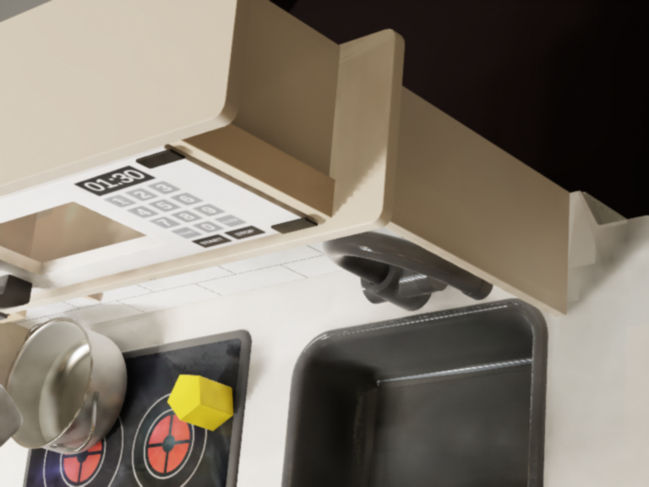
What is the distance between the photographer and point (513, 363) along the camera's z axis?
118.5 centimetres

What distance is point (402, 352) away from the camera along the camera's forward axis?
4.030 feet

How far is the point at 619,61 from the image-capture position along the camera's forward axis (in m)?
1.846

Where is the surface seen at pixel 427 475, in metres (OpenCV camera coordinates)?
(0.080, 0.182, 1.208)

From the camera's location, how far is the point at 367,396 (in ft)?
4.172

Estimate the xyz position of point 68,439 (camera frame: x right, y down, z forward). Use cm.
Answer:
(-22.4, 17.1, 135.0)

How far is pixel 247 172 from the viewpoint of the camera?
2.797ft

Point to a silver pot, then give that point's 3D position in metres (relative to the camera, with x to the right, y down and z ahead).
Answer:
(84, 387), at (-0.221, 0.133, 1.420)

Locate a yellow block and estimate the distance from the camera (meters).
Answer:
[216, 398], 1.270 meters

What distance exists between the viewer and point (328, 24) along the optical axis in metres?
2.216

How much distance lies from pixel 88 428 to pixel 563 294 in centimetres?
47.1

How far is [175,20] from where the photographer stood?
0.835 m

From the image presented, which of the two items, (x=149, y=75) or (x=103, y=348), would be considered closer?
(x=149, y=75)

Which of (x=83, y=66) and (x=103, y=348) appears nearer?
(x=83, y=66)

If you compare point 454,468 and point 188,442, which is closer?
point 454,468

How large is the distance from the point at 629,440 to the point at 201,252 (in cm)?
31.3

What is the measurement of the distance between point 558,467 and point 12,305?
387 millimetres

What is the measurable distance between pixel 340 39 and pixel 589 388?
1.201 meters

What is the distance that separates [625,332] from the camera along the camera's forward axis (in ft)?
3.474
